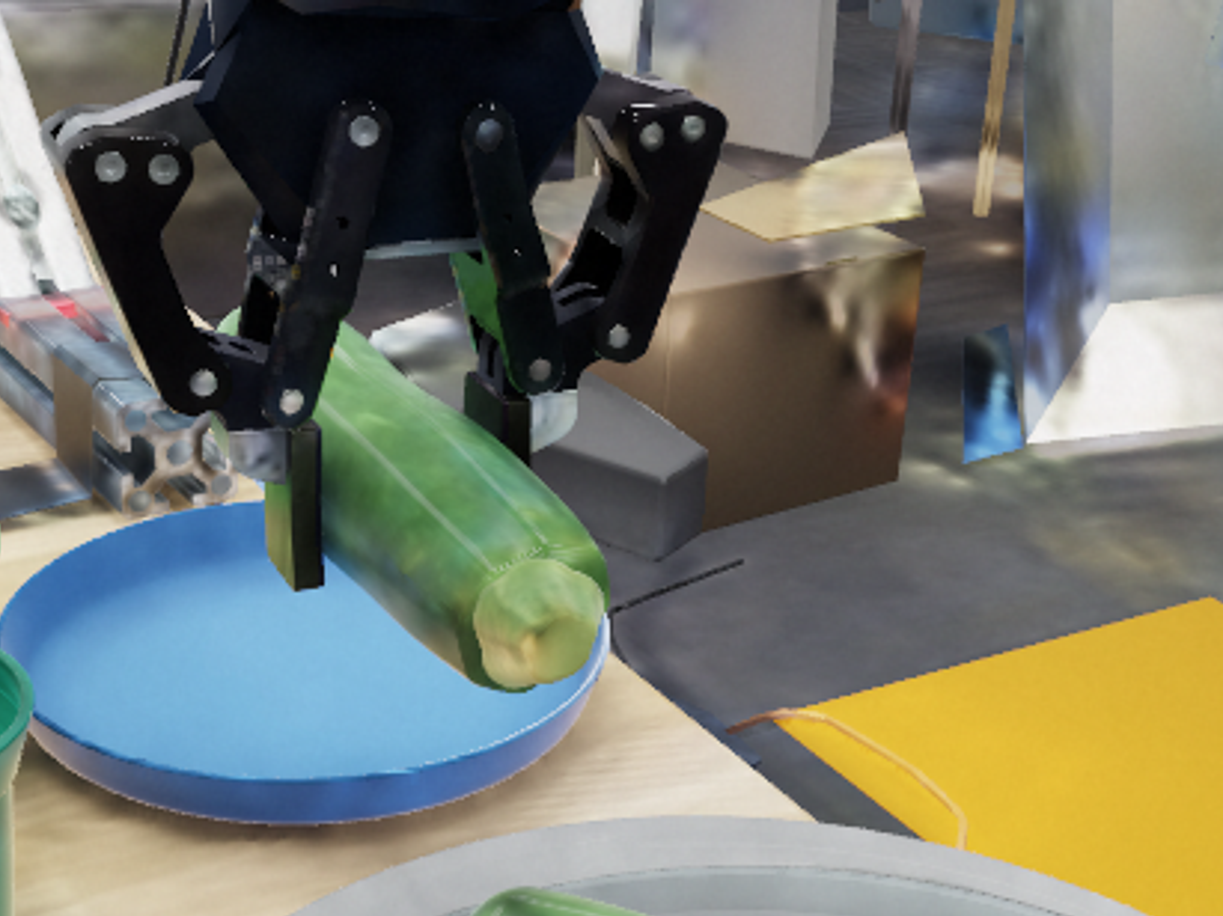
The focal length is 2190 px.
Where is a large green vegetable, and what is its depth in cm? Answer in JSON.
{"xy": [498, 539], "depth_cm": 41.4}
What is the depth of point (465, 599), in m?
0.407
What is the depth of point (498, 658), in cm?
40.2
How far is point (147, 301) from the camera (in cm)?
42.0
